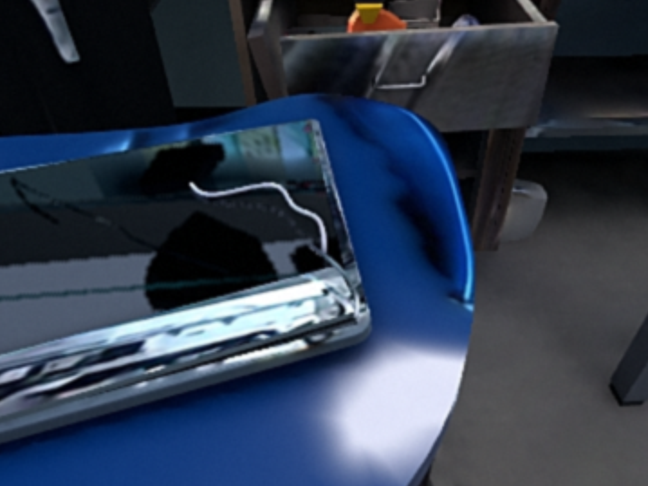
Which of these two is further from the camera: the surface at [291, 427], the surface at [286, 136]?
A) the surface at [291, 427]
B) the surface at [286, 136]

B)

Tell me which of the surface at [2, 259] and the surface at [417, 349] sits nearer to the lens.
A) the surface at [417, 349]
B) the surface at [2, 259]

A)

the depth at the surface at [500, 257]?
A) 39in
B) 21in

A)

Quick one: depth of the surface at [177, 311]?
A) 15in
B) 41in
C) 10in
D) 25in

C)

